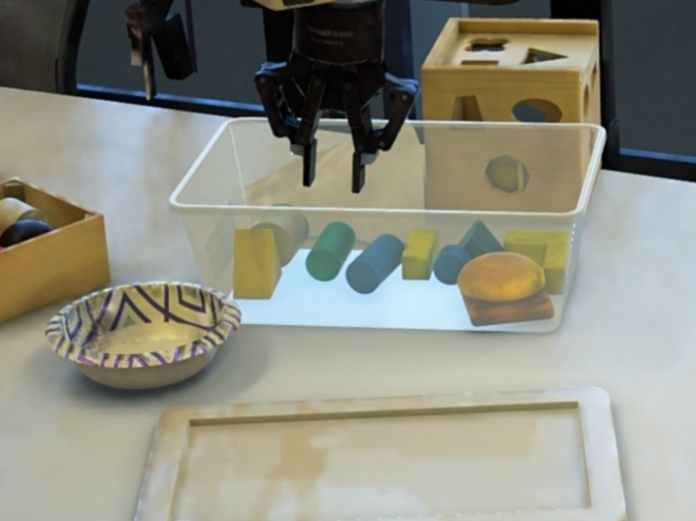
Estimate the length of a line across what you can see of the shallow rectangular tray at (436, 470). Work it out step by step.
True size ~ 33.5 cm
Edges: (142, 484), (618, 462)
Apparent size = sqrt((618 - 142)**2 + (484 - 462)**2) = 477 px
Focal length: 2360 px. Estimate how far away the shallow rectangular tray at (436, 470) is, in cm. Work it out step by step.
Depth = focal length * true size / apparent size = 2360 * 33.5 / 477 = 165.7 cm
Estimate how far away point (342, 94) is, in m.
1.96
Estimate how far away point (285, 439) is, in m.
1.73
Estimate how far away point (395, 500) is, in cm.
164.0
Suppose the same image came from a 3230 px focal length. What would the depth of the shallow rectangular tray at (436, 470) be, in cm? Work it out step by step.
Depth = focal length * true size / apparent size = 3230 * 33.5 / 477 = 226.8 cm
